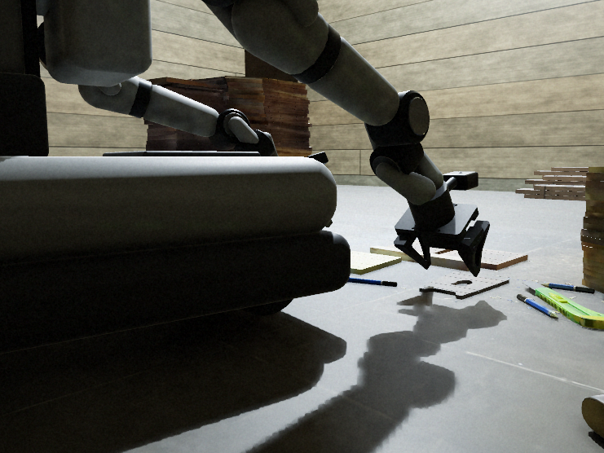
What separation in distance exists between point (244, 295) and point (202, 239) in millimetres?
68

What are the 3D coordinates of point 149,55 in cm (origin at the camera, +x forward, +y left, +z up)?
(59.7, 17.4, 19.6)

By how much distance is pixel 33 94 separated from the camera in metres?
0.54

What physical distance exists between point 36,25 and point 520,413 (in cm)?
60.7

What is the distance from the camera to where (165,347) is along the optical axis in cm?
55.2

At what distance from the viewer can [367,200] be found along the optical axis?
8.134ft

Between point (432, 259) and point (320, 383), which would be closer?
point (320, 383)

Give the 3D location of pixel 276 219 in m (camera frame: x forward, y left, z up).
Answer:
(0.533, 0.026, 0.007)

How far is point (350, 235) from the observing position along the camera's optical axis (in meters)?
1.32

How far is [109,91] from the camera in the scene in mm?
809

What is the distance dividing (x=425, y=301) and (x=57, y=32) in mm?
563

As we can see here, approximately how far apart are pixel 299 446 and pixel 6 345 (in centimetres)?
23.6

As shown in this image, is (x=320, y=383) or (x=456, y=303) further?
(x=456, y=303)

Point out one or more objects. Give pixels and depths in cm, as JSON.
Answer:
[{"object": "pale yellow panel", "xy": [364, 264], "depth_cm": 91.8}, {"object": "brown grooved panel", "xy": [505, 257], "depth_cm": 95.8}, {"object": "green utility knife", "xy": [562, 305], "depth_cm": 64.5}]

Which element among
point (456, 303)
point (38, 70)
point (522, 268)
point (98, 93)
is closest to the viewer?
point (38, 70)

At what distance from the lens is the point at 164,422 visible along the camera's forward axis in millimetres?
396

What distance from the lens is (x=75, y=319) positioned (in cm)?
42.7

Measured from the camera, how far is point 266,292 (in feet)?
1.72
